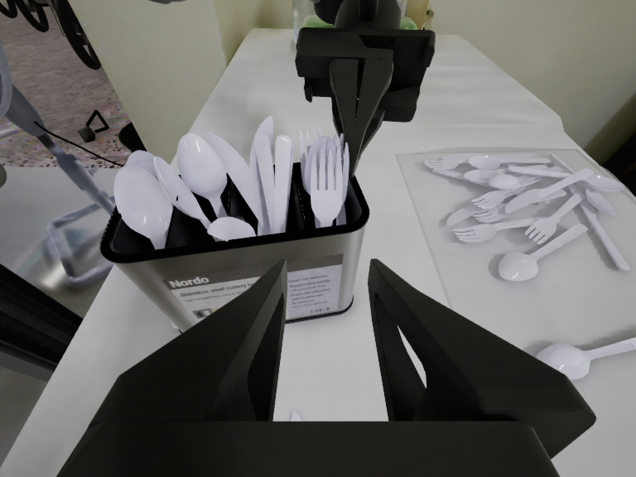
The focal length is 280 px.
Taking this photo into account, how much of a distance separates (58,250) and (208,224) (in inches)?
56.30

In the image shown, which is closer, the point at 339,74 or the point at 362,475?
the point at 362,475

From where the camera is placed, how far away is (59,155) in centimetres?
87.1

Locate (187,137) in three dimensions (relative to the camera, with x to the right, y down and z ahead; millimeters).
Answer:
(-94, -73, 202)

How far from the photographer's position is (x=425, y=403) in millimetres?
65

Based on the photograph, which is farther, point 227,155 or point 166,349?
point 227,155

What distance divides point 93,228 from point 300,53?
1503 millimetres

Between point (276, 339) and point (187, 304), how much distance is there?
14.8cm

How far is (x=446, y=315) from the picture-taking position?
70 mm

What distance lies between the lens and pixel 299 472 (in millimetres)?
39

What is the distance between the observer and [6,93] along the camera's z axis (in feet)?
1.919

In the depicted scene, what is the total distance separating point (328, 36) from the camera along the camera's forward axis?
20.6cm

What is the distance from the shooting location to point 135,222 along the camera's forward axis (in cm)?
20.3

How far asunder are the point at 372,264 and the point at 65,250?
1.567m

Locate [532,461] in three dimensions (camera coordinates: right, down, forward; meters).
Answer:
(0.029, 0.030, 0.038)

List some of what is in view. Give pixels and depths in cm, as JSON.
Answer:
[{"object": "white knife", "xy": [230, 157], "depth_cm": 21.8}, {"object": "white spoon", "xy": [193, 208], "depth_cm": 22.2}, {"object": "standing fan", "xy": [75, 252], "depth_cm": 121.1}]

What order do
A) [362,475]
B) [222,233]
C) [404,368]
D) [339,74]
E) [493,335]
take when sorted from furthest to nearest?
1. [339,74]
2. [222,233]
3. [404,368]
4. [493,335]
5. [362,475]

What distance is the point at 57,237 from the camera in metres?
1.257
